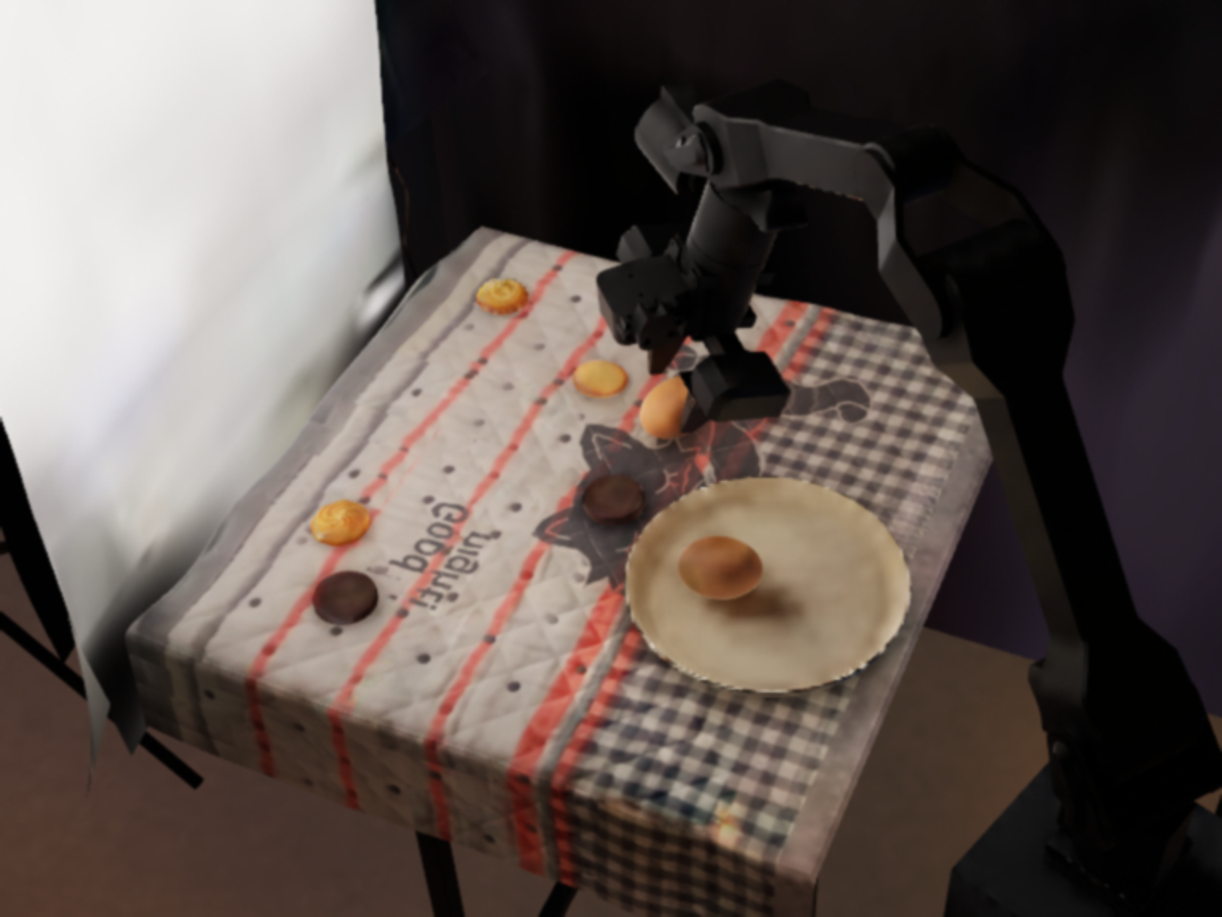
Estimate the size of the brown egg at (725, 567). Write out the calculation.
Real size ≈ 5.9 cm
Edge pixels: (677, 567), (763, 567)
Apparent size = 763 - 677 = 86 px
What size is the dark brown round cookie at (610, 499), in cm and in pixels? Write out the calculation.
Real size ≈ 4.5 cm
Edge pixels: (582, 499), (644, 499)
Apparent size = 644 - 582 = 62 px
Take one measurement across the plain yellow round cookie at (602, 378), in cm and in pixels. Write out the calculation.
Real size ≈ 4.4 cm
Edge pixels: (572, 378), (628, 378)
Apparent size = 628 - 572 = 56 px
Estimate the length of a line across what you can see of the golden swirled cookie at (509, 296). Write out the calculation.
Real size ≈ 4.4 cm
Edge pixels: (477, 296), (529, 296)
Apparent size = 529 - 477 = 52 px
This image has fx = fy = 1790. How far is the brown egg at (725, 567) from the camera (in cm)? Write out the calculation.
Distance from the camera = focal length · real size / apparent size = 1790 · 5.9 / 86 = 122.8 cm
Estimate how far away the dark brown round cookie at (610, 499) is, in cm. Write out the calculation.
Distance from the camera = focal length · real size / apparent size = 1790 · 4.5 / 62 = 129.9 cm
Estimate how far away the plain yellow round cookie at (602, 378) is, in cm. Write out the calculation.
Distance from the camera = focal length · real size / apparent size = 1790 · 4.4 / 56 = 140.6 cm
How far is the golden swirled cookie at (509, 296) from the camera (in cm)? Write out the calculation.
Distance from the camera = focal length · real size / apparent size = 1790 · 4.4 / 52 = 151.5 cm
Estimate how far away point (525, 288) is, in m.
1.489
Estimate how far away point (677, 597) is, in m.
1.246
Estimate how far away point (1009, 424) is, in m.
0.974
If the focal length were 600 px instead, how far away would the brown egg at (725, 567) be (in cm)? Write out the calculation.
Distance from the camera = focal length · real size / apparent size = 600 · 5.9 / 86 = 41.2 cm
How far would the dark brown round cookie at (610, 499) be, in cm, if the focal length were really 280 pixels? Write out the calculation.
Distance from the camera = focal length · real size / apparent size = 280 · 4.5 / 62 = 20.3 cm
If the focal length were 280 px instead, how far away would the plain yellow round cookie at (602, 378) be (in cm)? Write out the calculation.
Distance from the camera = focal length · real size / apparent size = 280 · 4.4 / 56 = 22.0 cm
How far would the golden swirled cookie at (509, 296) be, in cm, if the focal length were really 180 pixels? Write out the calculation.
Distance from the camera = focal length · real size / apparent size = 180 · 4.4 / 52 = 15.2 cm
